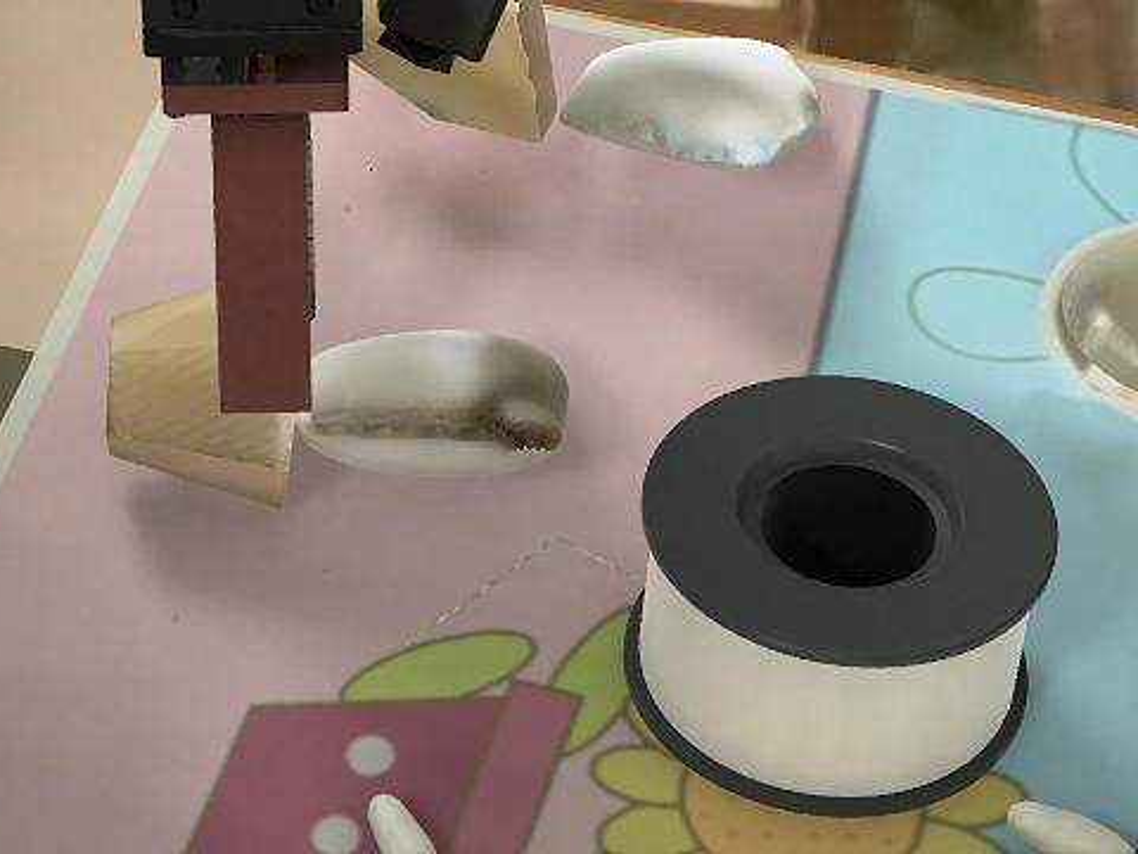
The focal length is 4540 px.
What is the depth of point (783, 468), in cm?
94.9
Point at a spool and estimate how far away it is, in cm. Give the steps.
Position in the image: (852, 542)
Endpoints: (814, 815), (865, 379)
Apparent span = √((865 - 814)² + (815 - 379)²) = 439 px
Actual span ≈ 9.6 cm
Distance = focal length · actual span / apparent span = 4540 · 9.6 / 439 = 99.3 cm
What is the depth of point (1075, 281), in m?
1.071
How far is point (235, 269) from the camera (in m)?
0.943
